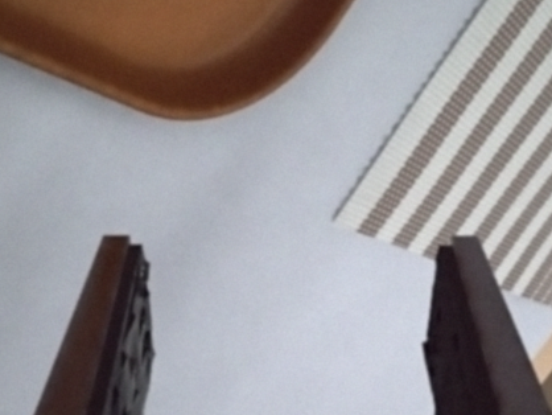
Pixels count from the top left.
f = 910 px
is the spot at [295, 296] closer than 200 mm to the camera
no

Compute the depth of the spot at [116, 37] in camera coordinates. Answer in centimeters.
18 cm

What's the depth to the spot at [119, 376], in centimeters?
11 cm

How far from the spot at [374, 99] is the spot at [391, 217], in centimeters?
5 cm

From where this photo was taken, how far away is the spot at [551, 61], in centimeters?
30 cm

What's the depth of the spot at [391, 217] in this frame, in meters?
0.29 m

